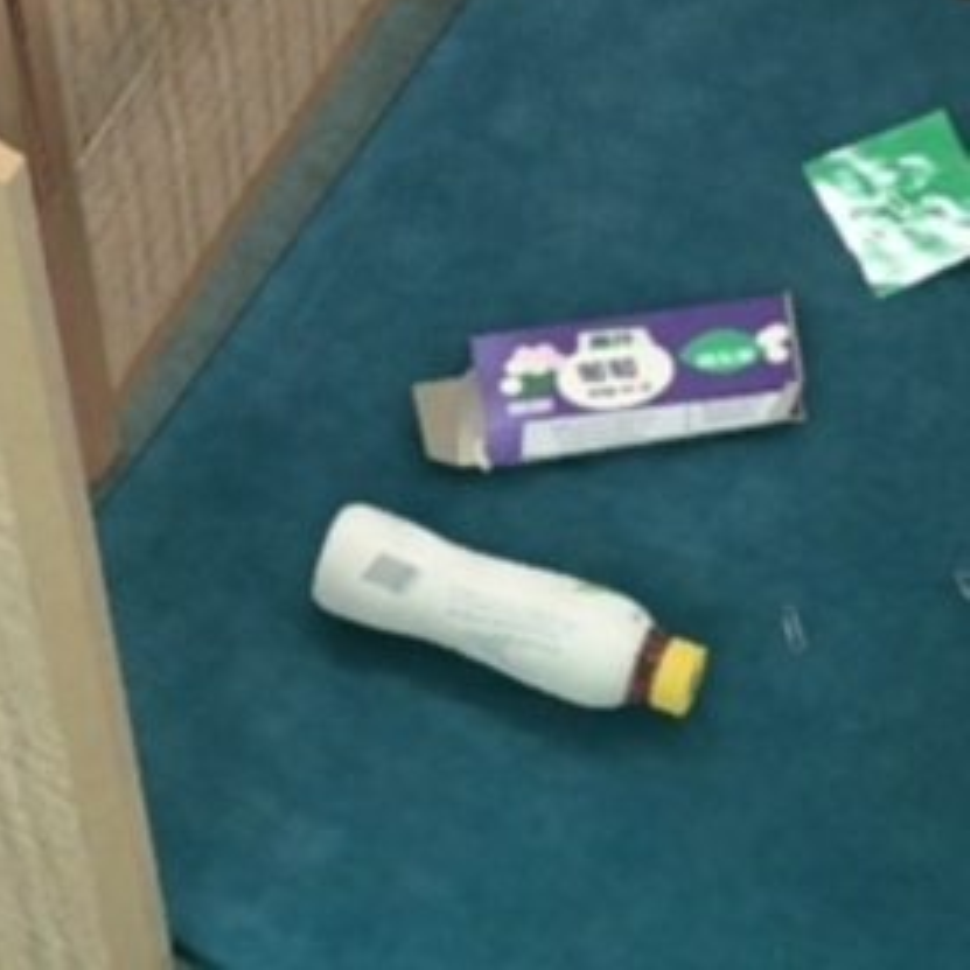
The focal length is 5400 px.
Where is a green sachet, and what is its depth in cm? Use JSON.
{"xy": [919, 194], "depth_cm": 311.1}
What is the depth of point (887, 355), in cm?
307.4
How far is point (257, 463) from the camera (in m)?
3.092
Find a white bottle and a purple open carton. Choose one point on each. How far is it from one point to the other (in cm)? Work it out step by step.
White bottle: at (453, 586), depth ≈ 297.5 cm
Purple open carton: at (751, 383), depth ≈ 305.2 cm
Offset across the image ≈ 20.9 cm
Depth offset = 305.2 - 297.5 = 7.7 cm
Straight-line distance = √(offset across the image² + depth offset²) = √(20.9² + 7.7²) = 22.3 cm
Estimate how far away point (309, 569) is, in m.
3.057
